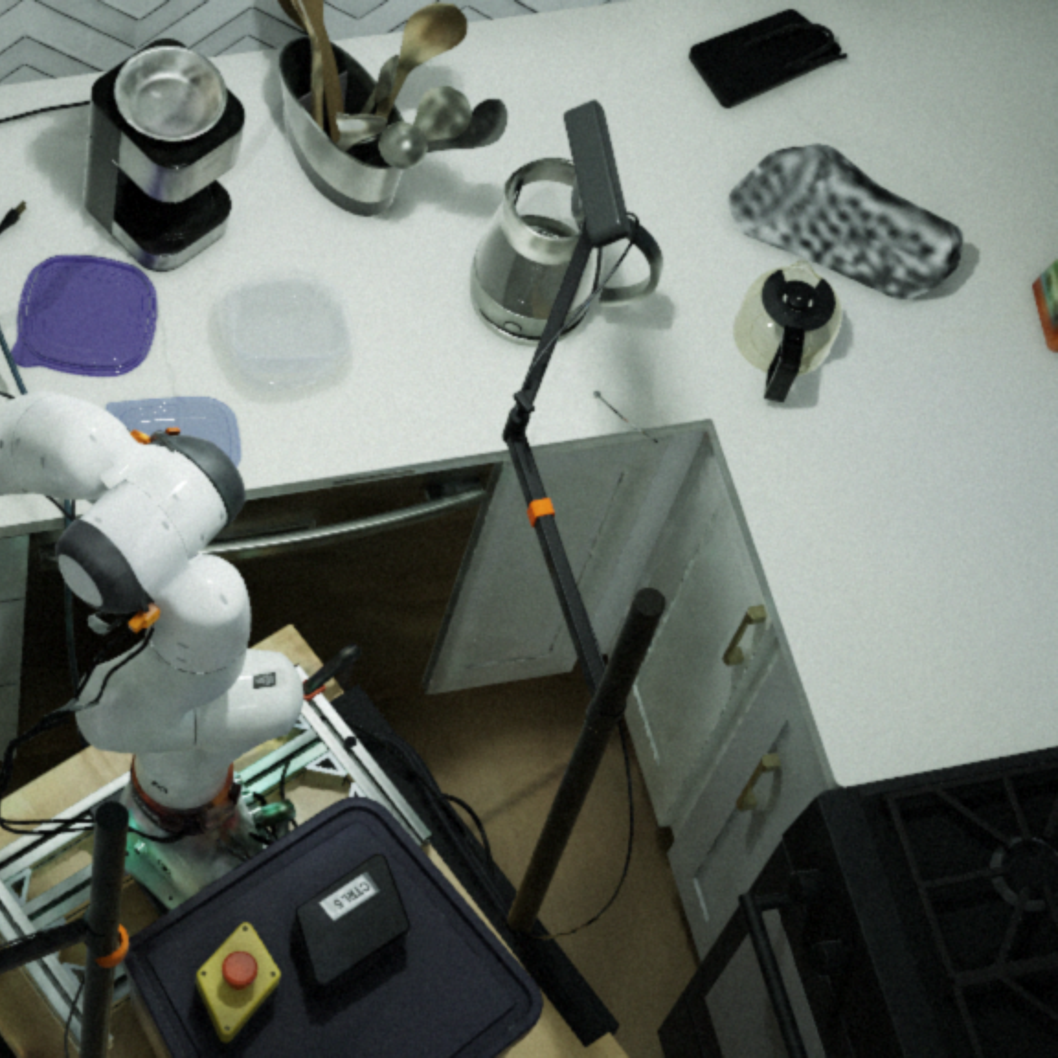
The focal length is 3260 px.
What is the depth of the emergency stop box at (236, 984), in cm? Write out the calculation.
True size ~ 10.3 cm
Edges: (205, 1019), (267, 951)
Apparent size = sqrt((267 - 205)**2 + (1019 - 951)**2) = 92 px
Distance = focal length * true size / apparent size = 3260 * 10.3 / 92 = 365.0 cm
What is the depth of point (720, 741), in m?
4.410
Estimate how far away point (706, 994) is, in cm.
438.7
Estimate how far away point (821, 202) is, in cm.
415.5
